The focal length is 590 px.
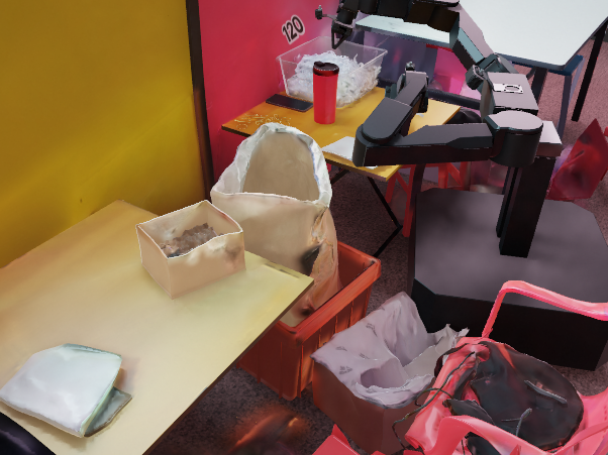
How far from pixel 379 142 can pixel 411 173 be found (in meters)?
0.841

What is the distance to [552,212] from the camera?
210.4 cm

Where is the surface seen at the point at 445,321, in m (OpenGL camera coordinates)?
(0.417, -0.276, -1.783)

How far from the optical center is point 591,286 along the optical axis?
1786 millimetres

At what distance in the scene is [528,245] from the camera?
1.858m

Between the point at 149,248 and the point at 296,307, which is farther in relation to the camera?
the point at 296,307

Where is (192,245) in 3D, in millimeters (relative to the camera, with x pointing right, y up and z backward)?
(-254, -41, -1338)

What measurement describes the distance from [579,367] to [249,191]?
1.104m

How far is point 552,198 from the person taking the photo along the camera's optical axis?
2.608 meters

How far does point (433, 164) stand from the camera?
8.142 ft

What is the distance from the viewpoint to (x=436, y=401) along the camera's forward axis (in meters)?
1.345

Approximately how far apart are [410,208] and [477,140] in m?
0.835

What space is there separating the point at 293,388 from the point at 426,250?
60.5 cm

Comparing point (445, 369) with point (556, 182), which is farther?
point (556, 182)

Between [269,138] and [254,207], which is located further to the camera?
[269,138]

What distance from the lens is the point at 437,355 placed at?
1.760 metres

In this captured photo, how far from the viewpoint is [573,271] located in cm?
183.7

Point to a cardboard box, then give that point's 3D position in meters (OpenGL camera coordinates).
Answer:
(194,277), at (-0.233, -0.107, -1.257)
